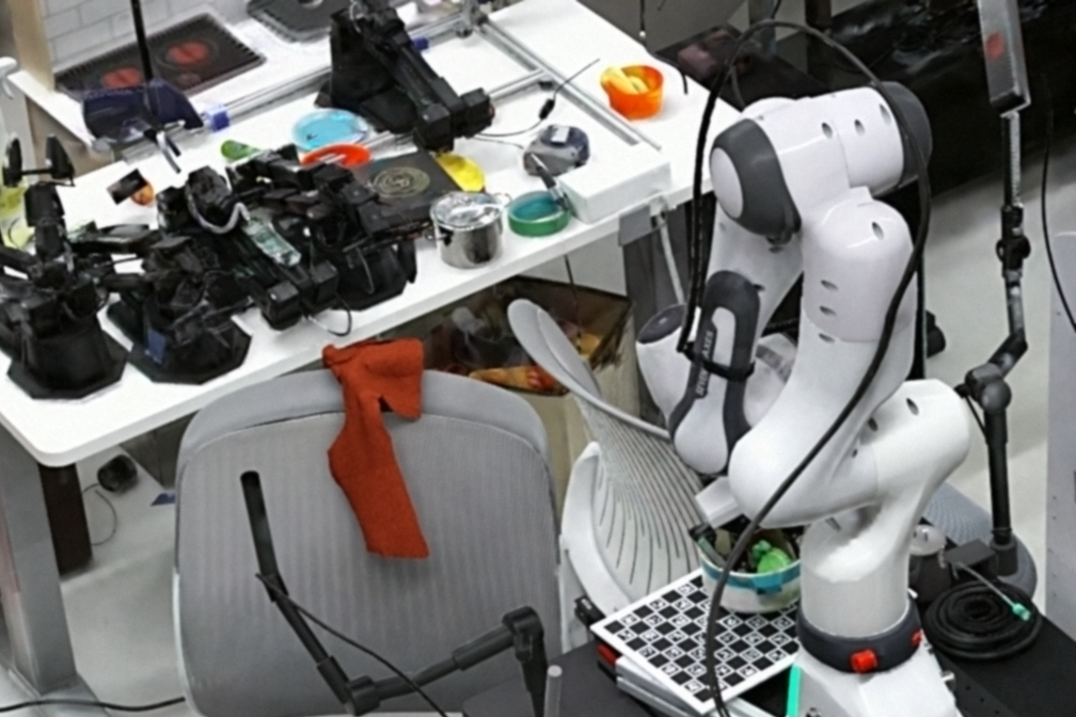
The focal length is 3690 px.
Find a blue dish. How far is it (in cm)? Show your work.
Pixel: (312, 131)
Edges: (287, 134), (364, 121)
Span in pixels = √((364 - 287)² + (134 - 121)²) = 78 px
True span ≈ 11.3 cm
Distance = focal length × true span / span in pixels = 3690 × 11.3 / 78 = 534.6 cm
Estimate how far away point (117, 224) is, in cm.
520.4
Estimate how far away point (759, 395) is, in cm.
383.4
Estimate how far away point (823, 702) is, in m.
3.85
